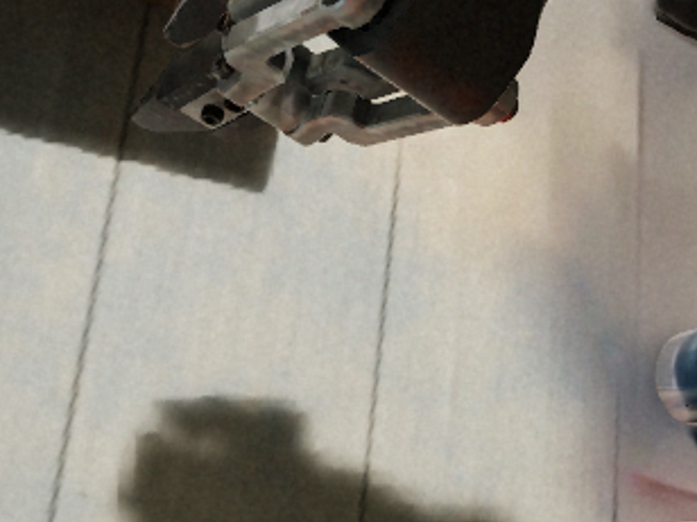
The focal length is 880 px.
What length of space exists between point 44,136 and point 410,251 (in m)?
0.244

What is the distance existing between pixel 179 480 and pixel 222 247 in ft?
0.470

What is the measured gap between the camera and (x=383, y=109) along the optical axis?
169 mm

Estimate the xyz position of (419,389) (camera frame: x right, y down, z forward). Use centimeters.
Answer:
(4.6, 8.4, 57.2)

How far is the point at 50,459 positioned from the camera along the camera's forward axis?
1.620 feet

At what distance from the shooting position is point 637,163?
0.666 meters

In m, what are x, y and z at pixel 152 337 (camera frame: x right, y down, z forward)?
(-0.117, 0.046, 0.525)

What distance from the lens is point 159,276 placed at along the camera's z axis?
53.4cm

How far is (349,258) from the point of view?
57.4cm

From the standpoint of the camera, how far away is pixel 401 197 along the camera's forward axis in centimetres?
59.6

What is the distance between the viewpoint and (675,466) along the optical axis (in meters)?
0.622

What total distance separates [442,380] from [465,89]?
453 millimetres

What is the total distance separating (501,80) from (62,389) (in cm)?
42.1

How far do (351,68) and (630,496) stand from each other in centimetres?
51.2

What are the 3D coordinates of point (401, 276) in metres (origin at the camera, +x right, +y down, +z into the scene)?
(0.035, 0.011, 0.584)

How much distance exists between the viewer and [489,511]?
570 mm

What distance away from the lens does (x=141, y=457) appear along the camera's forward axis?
509 mm

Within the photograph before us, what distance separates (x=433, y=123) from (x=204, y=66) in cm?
5.7
